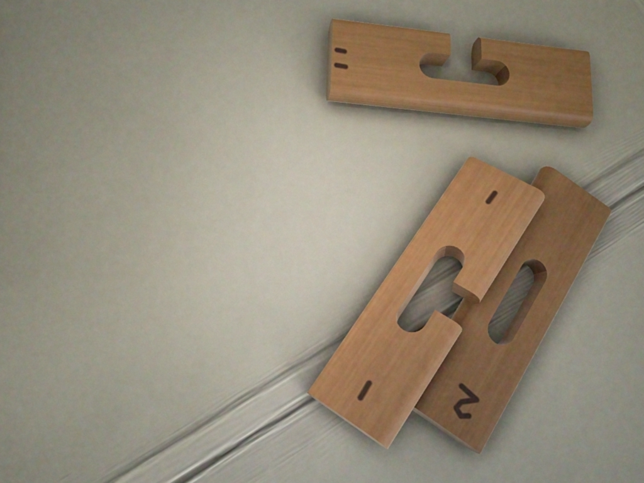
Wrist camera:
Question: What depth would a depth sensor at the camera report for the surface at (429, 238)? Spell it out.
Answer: twenty centimetres

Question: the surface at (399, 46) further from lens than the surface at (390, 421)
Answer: yes

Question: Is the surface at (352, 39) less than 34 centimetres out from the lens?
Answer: yes

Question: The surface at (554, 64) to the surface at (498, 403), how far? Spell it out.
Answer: twelve centimetres

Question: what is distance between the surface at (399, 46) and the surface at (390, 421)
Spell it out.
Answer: twelve centimetres

